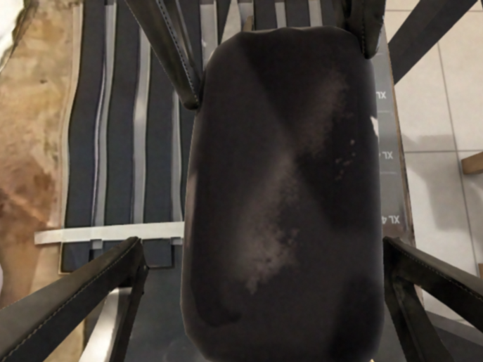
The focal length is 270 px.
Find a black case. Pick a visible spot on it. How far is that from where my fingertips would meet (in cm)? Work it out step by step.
Where the fingertips would meet: pixel (261, 250), depth ≈ 10.1 cm
Black case: pixel (268, 99), depth ≈ 8.1 cm
Forward = object depth - fingertip depth = 8.1 - 10.1 = -2.0 cm
Right of the fingertips ≈ 0.1 cm
Down from the fingertips ≈ -4.9 cm
Straight-line distance = √(forward² + right² + down²) = √((-2.0)² + 0.1² + (-4.9)²) = 5.3 cm
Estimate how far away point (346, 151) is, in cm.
7.5
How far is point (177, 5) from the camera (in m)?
0.101
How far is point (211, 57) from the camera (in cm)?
9.3
